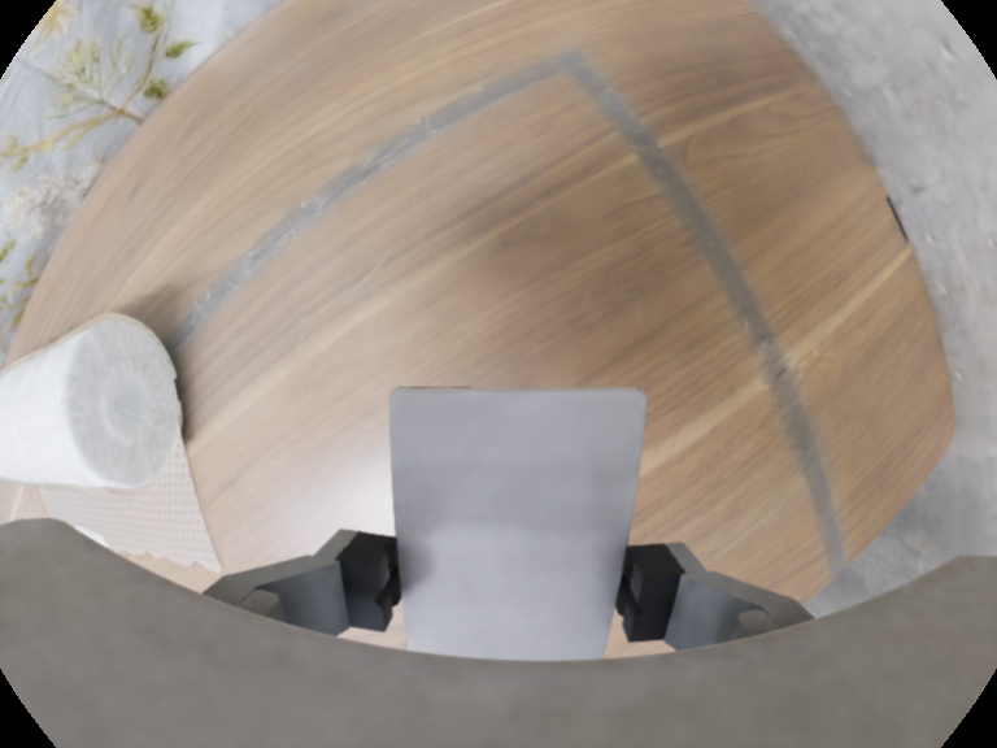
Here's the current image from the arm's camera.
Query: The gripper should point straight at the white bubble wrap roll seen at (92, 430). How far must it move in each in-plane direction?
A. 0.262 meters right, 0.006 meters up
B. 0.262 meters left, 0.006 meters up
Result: B.
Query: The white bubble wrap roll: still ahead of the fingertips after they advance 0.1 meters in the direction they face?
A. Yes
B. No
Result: B.
